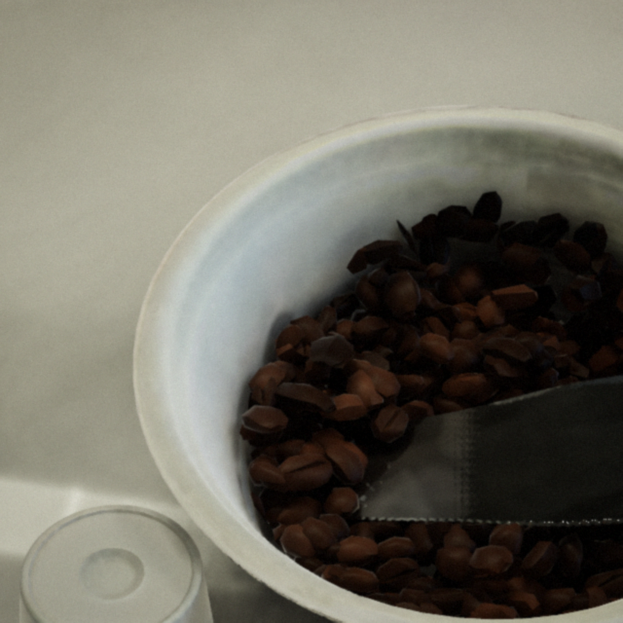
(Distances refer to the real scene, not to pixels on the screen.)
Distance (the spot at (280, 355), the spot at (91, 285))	73 mm
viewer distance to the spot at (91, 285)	561 mm
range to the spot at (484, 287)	529 mm
